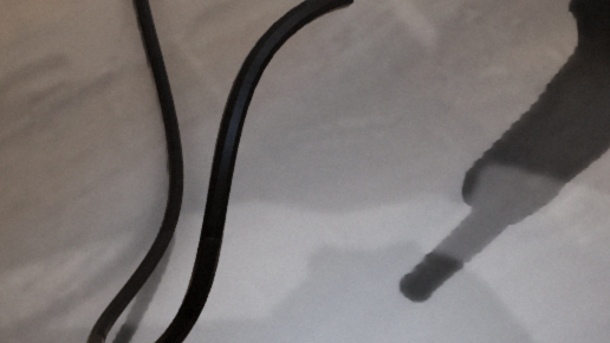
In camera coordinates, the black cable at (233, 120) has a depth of 262 millimeters.
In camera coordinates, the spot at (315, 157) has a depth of 444 millimeters.
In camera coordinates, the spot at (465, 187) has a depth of 442 millimeters.
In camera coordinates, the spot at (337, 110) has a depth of 455 millimeters.
